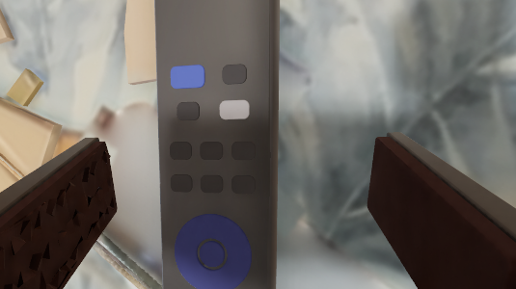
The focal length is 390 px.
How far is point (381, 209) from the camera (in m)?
0.090
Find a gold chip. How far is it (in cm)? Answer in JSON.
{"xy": [23, 89], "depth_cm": 16.8}
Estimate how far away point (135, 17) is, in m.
0.148
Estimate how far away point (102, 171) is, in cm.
9.3
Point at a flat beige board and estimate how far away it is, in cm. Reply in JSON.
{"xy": [27, 144], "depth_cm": 16.8}
